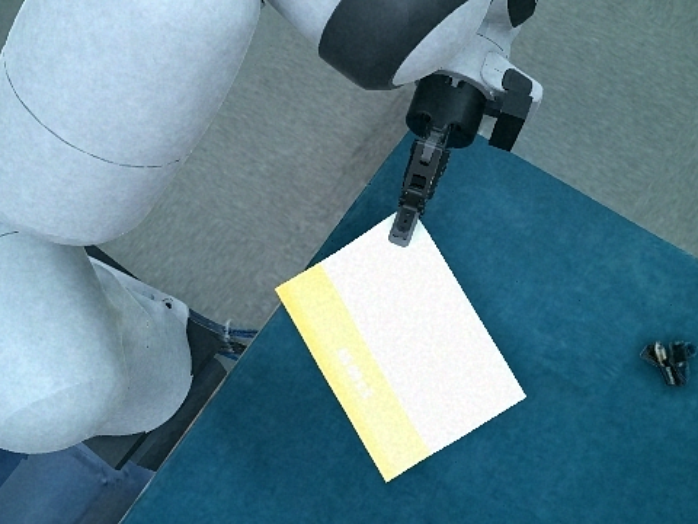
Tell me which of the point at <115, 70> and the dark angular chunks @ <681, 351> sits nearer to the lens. Of the point at <115, 70> and the dark angular chunks @ <681, 351>, the one in front from the camera's view is the point at <115, 70>.
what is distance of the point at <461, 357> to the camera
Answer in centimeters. The camera's distance to the point at <461, 357> comes out to 77.0 centimetres.
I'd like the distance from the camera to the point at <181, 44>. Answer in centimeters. The point at <181, 44> appears at a camera distance of 35.5 centimetres.
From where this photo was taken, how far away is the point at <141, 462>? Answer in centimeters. The image puts the point at <141, 462> at a depth of 86.2 centimetres.
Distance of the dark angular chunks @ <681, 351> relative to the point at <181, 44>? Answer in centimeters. The 3D distance between the point at <181, 44> and the dark angular chunks @ <681, 351> comes to 70.7 centimetres.
